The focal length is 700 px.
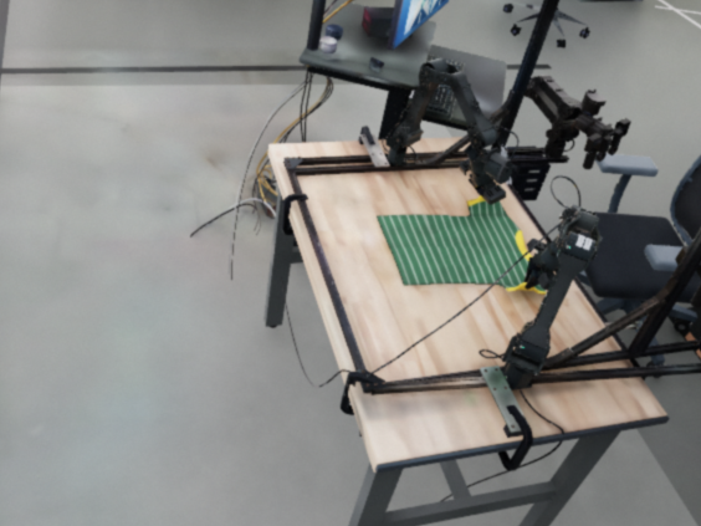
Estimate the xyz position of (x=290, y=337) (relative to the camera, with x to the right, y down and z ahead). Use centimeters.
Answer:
(-25.0, 30.9, 290.1)

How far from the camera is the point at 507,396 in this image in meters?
1.706

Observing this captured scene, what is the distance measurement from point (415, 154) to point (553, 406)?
3.306 feet

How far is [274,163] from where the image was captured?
2298 millimetres

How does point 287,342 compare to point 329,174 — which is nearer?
point 329,174

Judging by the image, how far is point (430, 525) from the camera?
240.6cm

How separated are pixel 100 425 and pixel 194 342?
1.642 feet

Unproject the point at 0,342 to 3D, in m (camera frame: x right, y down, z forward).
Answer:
(-1.349, 0.307, 2.646)

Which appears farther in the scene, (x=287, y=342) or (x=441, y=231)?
(x=287, y=342)

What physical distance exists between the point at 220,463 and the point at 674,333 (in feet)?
7.050

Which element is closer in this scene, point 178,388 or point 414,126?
point 414,126

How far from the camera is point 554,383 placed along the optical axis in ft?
5.887

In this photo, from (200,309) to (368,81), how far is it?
1166 mm

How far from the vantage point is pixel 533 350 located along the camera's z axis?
1672mm

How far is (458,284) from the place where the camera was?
2.003 m

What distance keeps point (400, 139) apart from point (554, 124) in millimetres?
602

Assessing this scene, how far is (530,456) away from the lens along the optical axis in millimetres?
2673

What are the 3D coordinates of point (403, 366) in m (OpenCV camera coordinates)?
(0.131, 0.257, 1.754)

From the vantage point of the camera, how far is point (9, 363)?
8.480 feet

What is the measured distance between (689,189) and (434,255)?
1553 mm

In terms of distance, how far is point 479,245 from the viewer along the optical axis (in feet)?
7.003

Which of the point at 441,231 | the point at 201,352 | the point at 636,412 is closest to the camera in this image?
the point at 636,412

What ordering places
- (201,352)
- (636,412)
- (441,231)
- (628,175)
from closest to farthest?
(636,412) → (441,231) → (201,352) → (628,175)
